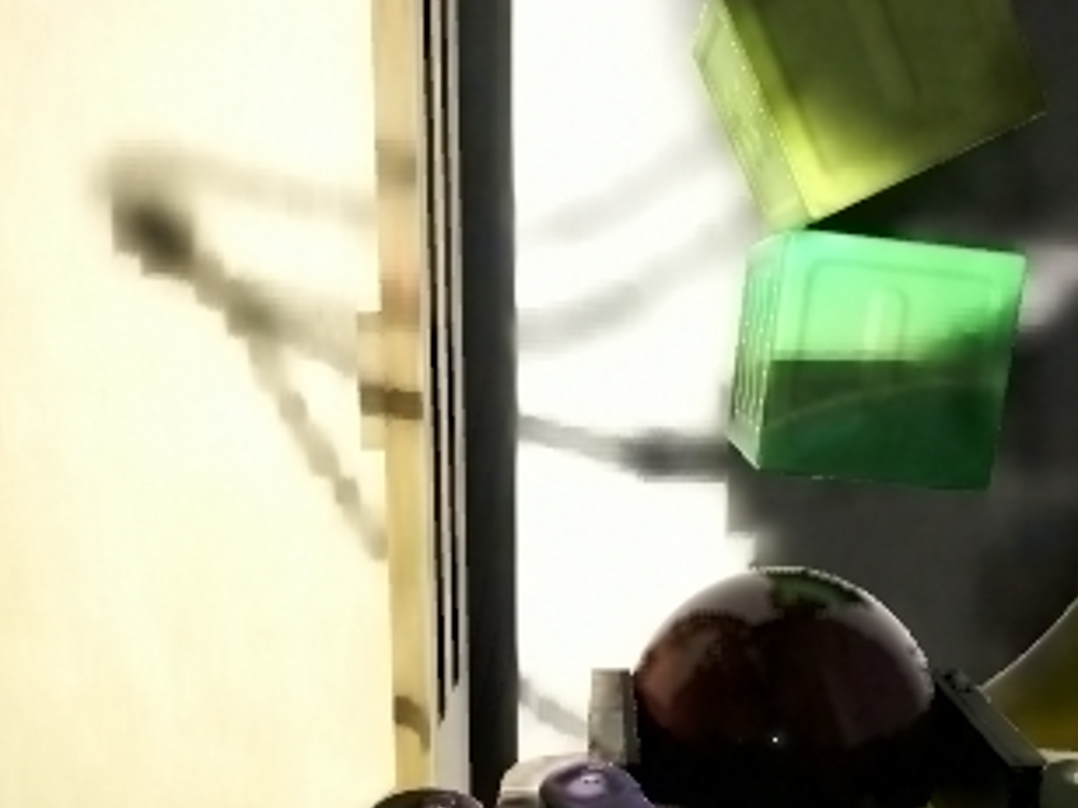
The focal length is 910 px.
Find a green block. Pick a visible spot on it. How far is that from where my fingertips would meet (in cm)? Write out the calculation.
Where the fingertips would meet: at (772, 714), depth ≈ 16.4 cm
Green block: at (834, 386), depth ≈ 19.9 cm
Ahead = object depth - fingertip depth = 19.9 - 16.4 = 3.5 cm
Right of the fingertips ≈ 1.8 cm
Down from the fingertips ≈ -6.3 cm
Total distance = √(ahead² + right² + down²) = √(3.5² + 1.8² + (-6.3)²) = 7.4 cm
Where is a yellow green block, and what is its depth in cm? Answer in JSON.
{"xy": [852, 82], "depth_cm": 18.8}
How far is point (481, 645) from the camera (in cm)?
26.0
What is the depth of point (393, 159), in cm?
18.3
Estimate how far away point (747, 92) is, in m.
0.199
